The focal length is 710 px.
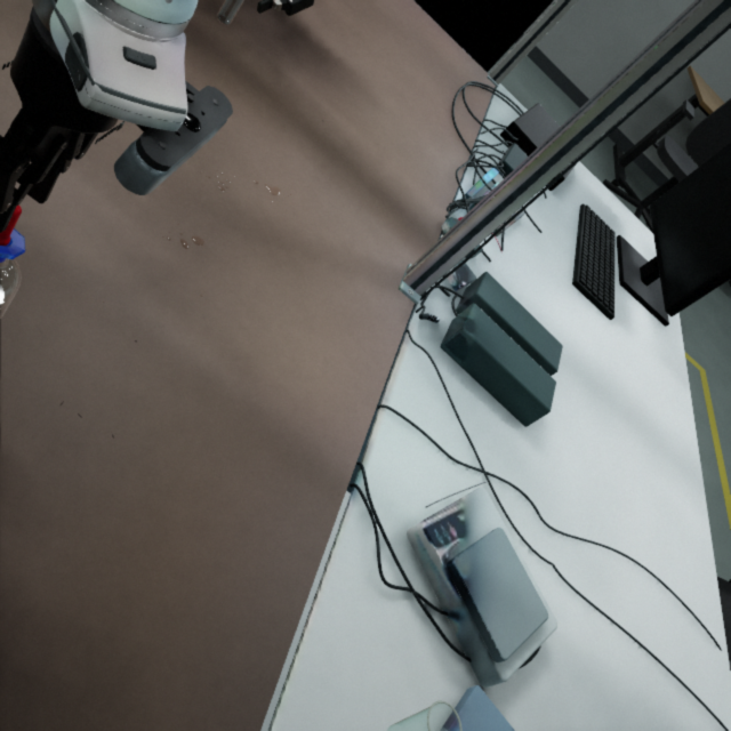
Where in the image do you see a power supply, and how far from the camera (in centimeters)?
(476, 350), 112.1 centimeters

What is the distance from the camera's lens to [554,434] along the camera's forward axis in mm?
1221

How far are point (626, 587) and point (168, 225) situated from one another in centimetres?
86.2

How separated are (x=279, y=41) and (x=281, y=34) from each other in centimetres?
3.1

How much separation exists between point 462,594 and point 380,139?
3.012 ft

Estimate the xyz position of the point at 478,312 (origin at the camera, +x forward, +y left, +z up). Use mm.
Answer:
(1165, -183, 87)

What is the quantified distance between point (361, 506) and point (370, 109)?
35.87 inches

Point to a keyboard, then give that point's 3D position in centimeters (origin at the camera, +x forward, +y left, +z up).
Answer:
(601, 255), at (178.8, -59.0, 27.6)

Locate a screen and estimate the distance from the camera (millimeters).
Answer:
[692, 267], 1680 millimeters

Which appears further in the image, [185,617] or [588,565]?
[588,565]

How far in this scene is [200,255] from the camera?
0.909 metres

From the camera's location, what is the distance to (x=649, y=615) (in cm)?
110.9

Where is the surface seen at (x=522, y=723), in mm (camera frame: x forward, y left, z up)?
(829, -182, -416)

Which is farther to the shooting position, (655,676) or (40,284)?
(655,676)

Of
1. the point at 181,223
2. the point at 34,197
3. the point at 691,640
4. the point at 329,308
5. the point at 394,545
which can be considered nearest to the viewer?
the point at 34,197

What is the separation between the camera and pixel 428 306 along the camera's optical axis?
1189mm

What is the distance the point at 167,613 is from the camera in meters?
0.636

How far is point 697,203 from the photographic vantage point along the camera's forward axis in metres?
1.851

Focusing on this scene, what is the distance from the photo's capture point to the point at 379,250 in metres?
1.183

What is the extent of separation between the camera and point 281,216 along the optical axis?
3.485 feet
